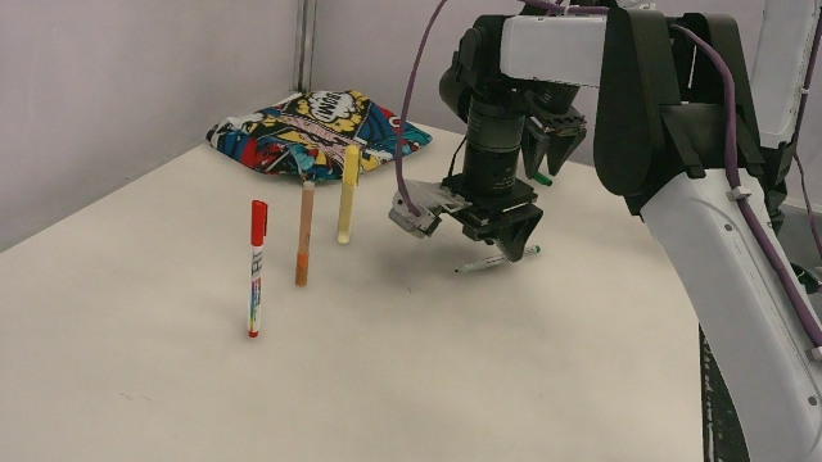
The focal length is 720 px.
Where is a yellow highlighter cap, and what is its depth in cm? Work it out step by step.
Position in the image: (348, 168)
Edges: (350, 184), (354, 146)
Size in pixels = √((354 - 350)² + (184 - 146)²) = 38 px
Real size ≈ 4.3 cm
Depth = focal length · real size / size in pixels = 720 · 4.3 / 38 = 81.5 cm
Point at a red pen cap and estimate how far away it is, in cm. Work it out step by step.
Position in the image: (260, 220)
Edges: (257, 246), (260, 200)
Size in pixels = √((260 - 257)² + (246 - 200)²) = 46 px
Real size ≈ 4.1 cm
Depth = focal length · real size / size in pixels = 720 · 4.1 / 46 = 64.2 cm
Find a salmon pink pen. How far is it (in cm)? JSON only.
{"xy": [305, 213], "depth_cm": 71.8}
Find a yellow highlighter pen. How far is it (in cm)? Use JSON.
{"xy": [343, 236], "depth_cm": 84.5}
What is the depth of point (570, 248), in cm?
92.3
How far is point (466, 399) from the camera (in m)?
0.641
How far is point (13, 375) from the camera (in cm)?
59.0
